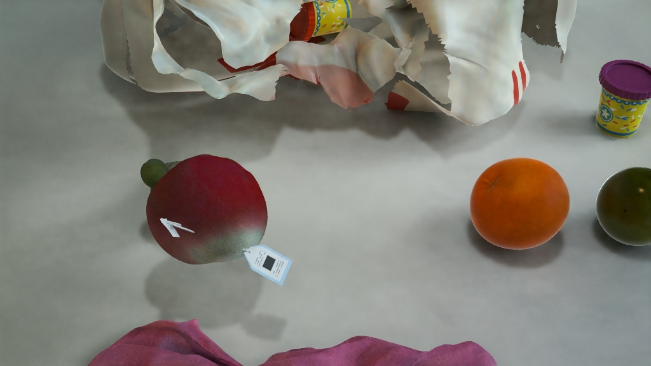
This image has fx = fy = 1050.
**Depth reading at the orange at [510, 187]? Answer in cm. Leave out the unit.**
79.9

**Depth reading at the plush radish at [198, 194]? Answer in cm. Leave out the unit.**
70.9

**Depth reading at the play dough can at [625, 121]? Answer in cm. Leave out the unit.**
94.7

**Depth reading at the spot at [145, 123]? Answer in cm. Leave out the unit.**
94.0

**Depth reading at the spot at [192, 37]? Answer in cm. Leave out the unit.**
102.5

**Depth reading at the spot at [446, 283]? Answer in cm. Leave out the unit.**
80.7

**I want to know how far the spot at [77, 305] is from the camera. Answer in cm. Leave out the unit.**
76.8

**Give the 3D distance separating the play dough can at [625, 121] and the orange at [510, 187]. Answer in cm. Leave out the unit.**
20.6

